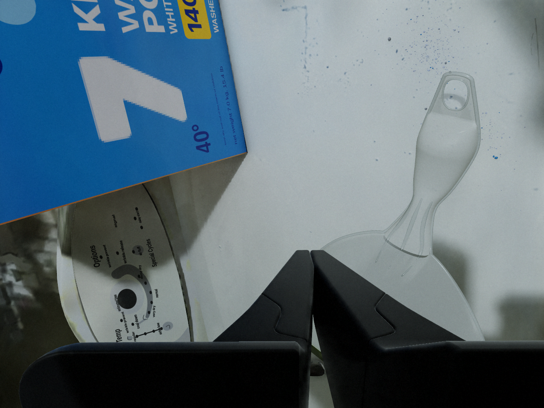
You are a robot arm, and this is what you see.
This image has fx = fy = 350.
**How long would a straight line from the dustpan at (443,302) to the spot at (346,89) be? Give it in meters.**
As the crow flies, the dustpan at (443,302) to the spot at (346,89) is 0.170 metres.

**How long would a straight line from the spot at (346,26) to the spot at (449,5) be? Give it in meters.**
As the crow flies, the spot at (346,26) to the spot at (449,5) is 0.072 metres.

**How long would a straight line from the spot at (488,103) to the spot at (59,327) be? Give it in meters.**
As the crow flies, the spot at (488,103) to the spot at (59,327) is 0.825 metres.

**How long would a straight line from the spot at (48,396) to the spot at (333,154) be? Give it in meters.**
As the crow flies, the spot at (48,396) to the spot at (333,154) is 0.279 metres.

